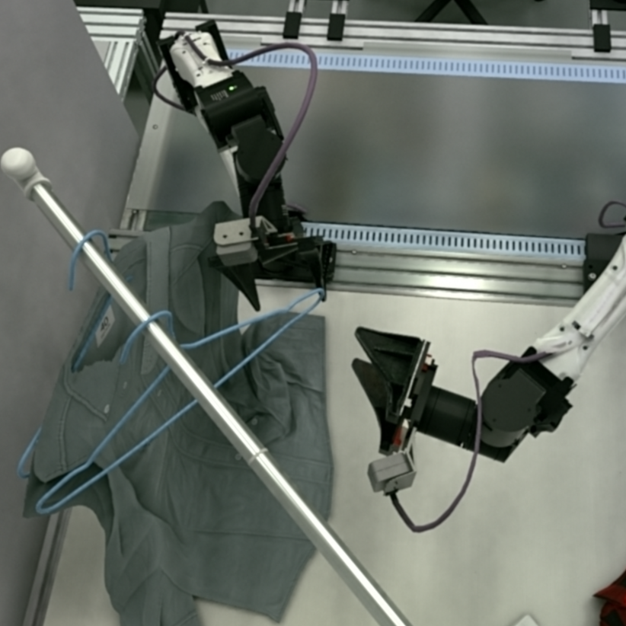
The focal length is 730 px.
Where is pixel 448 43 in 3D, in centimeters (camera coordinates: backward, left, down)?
(-144.6, -27.0, -53.7)

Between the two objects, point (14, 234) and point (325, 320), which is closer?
point (14, 234)

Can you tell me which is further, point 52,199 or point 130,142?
point 130,142

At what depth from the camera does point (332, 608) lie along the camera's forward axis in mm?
1054

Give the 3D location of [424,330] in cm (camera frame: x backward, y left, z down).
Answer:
(-120.8, -18.5, 3.0)

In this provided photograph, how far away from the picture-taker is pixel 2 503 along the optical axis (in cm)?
104.0

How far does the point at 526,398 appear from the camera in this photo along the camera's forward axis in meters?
0.751

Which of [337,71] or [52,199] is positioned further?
[337,71]

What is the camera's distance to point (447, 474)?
1114 millimetres

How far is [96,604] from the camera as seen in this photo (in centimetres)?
108.3

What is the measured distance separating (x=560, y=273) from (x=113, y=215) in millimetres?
801

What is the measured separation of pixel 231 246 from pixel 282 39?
0.804 meters

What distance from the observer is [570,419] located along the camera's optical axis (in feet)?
3.710

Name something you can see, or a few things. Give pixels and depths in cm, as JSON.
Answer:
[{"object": "empty blue hanger", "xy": [110, 467], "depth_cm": 81.5}]

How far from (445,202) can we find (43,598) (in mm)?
919

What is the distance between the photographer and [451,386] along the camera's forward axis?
45.96 inches

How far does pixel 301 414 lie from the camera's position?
1.160 m

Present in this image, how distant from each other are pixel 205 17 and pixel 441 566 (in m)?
1.160
